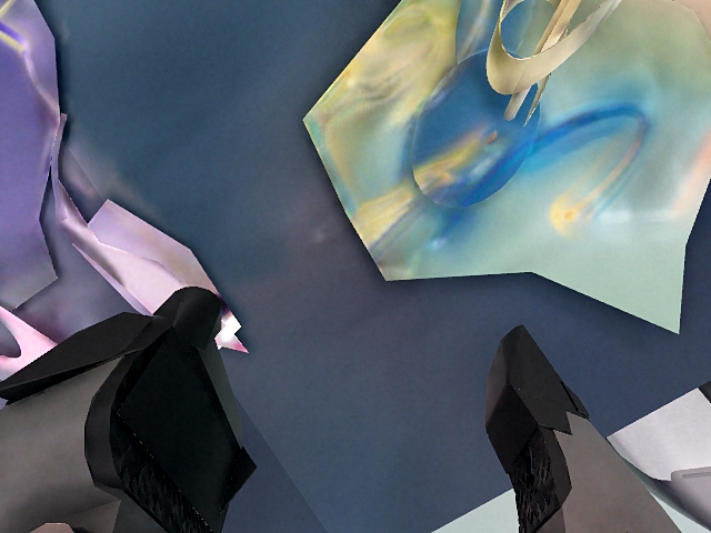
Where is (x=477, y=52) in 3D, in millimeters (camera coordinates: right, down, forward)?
(54, -95, 125)

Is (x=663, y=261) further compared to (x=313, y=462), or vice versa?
(x=313, y=462)

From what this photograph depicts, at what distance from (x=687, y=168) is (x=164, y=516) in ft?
0.65

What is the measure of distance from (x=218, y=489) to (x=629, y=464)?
31.39 inches

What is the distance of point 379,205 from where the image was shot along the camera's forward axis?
0.433 ft

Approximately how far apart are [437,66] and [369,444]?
18.3 cm

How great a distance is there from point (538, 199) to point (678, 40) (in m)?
0.08

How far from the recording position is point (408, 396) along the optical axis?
0.451 feet

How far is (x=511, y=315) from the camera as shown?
5.16 inches

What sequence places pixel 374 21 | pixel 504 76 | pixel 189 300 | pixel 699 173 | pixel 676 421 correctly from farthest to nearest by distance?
pixel 676 421 → pixel 374 21 → pixel 699 173 → pixel 504 76 → pixel 189 300

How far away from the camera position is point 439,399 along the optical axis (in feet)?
0.44

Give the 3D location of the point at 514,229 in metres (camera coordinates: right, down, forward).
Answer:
(0.070, -0.016, 0.124)

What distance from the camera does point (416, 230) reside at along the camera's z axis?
130 mm

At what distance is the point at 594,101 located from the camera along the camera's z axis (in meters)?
0.12

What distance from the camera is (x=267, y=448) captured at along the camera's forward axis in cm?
14.7

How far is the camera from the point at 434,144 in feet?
0.41

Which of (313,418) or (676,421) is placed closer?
(313,418)

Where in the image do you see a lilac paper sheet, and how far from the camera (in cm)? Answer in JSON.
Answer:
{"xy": [116, 232], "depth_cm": 15.6}
